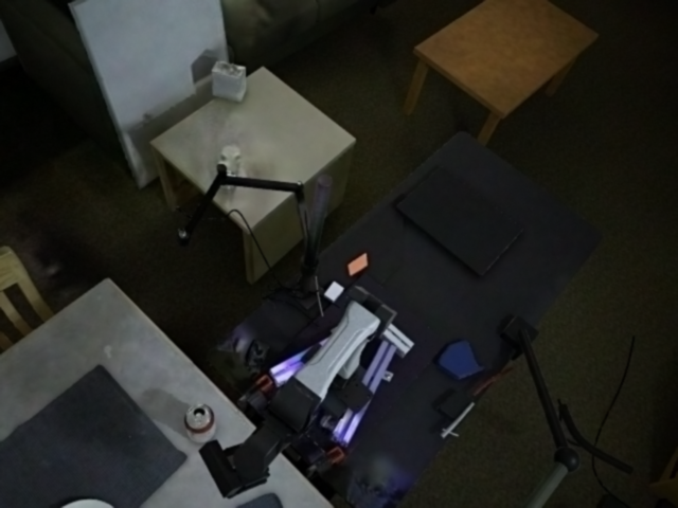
- How far is it from the small blue block located at (461, 354) over to the laptop computer located at (443, 207) (centimeters)? Use a full sentence.
- The distance of the small blue block located at (461, 354) from the laptop computer located at (443, 207) is about 49 centimetres.
- quick q: the drink can located at (201, 417) farther from cam than the white carton located at (232, 82)?
- nope
- camera to the chair located at (13, 271) distance pls
Use centimeters. Use a full sentence.
- Measured from the camera, the chair located at (13, 271) is 139 centimetres away.
- What is the depth value of the small blue block located at (461, 354) (centimeters)? Use a full sentence.
- Looking through the camera, the small blue block located at (461, 354) is about 153 centimetres away.
- How much extra distance from the camera does the point at (101, 115) have compared with the laptop computer located at (443, 207) (centimeters)? Use a full sentence.
- Taking the laptop computer located at (443, 207) as the reference, the point at (101, 115) is farther away by 42 centimetres.
- Which one's nearer, the point at (423, 487) or the point at (295, 492)? Use a full sentence.
- In the comparison between the point at (423, 487) and the point at (295, 492), the closer to the camera is the point at (295, 492).
- is the point at (203, 32) behind the point at (359, 468) depth-wise
- yep
